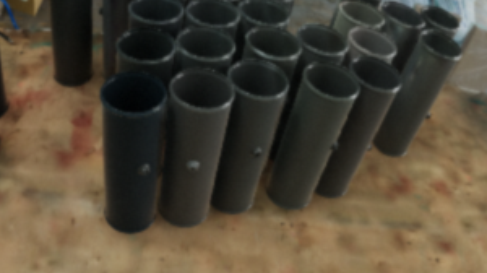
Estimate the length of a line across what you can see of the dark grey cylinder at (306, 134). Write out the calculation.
True size ≈ 8.8 cm
Opposite edges: (285, 127), (337, 146)
Apparent size = √((337 - 285)² + (146 - 127)²) = 55 px
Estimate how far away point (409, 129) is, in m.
1.002
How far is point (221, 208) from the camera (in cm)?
89.1
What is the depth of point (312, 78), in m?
0.795
